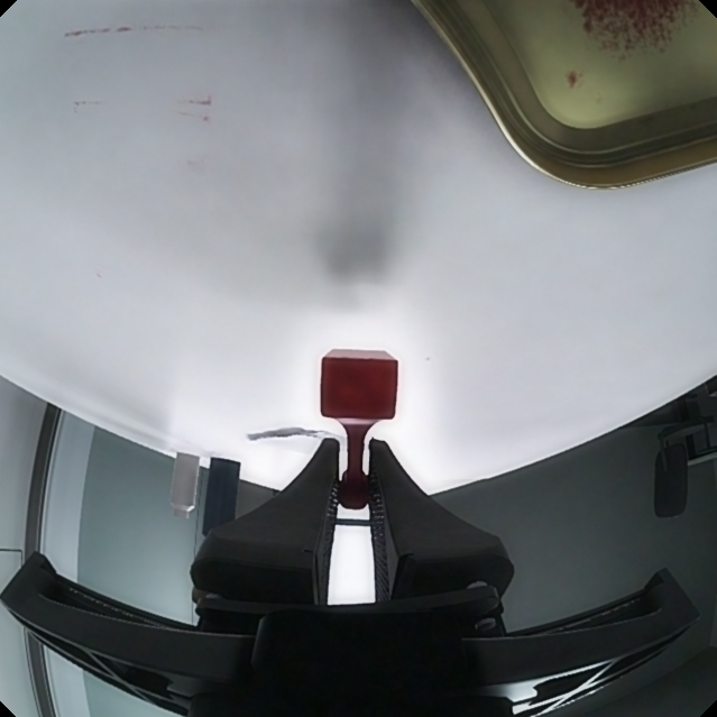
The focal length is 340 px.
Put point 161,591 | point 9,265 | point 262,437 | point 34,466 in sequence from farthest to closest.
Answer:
point 161,591 > point 34,466 > point 262,437 > point 9,265

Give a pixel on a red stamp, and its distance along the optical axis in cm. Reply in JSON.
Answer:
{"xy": [370, 375], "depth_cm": 9.1}

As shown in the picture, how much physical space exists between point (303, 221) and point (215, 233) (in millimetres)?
29

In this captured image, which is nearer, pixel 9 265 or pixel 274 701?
pixel 274 701

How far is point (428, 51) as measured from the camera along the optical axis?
46mm

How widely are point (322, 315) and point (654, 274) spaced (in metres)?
0.14

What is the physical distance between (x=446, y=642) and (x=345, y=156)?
0.09 metres

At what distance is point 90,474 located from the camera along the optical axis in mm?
913

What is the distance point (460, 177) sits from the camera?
0.242 feet

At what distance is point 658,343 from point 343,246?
0.18m

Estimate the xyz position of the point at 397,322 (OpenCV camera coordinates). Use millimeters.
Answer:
(16, -15, 138)

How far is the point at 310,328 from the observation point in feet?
0.48

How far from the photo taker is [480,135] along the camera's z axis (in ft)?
0.20

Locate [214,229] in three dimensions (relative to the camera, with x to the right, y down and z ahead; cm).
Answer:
(-4.4, -3.9, 9.2)

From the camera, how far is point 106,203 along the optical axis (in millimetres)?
77

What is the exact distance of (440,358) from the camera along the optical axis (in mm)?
167

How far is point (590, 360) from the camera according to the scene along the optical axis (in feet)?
0.53

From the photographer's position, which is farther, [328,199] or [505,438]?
[505,438]
